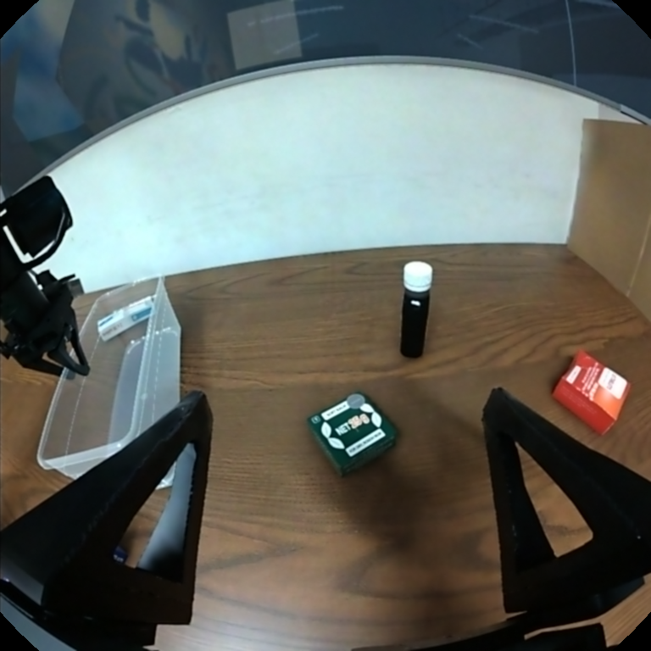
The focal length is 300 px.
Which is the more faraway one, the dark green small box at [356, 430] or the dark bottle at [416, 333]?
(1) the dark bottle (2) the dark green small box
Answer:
1
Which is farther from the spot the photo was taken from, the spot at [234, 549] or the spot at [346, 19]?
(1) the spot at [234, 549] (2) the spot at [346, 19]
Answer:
2
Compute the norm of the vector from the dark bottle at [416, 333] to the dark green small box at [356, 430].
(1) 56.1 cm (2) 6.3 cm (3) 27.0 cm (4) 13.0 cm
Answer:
4
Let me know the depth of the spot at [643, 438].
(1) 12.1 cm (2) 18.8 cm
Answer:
2
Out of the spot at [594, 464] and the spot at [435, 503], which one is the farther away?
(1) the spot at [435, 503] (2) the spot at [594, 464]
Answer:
1
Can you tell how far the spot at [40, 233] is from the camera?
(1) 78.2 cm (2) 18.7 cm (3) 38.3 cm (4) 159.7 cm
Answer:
2
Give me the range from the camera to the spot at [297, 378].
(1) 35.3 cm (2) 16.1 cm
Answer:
1
